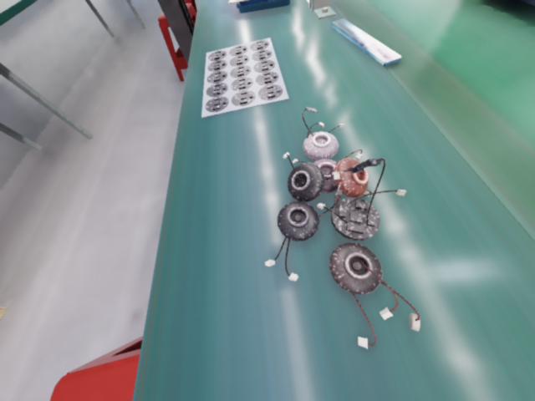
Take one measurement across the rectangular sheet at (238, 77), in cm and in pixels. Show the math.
Actual size: about 14.3 cm
Edges: (204, 86), (279, 68)
Size in the image = sqrt((279 - 204)^2 + (86 - 68)^2) = 77 px
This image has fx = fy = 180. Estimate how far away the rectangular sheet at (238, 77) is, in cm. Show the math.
Distance = focal length * actual size / size in the image = 180 * 14.3 / 77 = 33.4 cm
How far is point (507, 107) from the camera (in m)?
0.22
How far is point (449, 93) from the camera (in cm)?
24.2
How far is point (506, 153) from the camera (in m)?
0.19
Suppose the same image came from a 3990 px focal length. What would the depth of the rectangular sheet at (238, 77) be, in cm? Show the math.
Distance = focal length * actual size / size in the image = 3990 * 14.3 / 77 = 741.0 cm
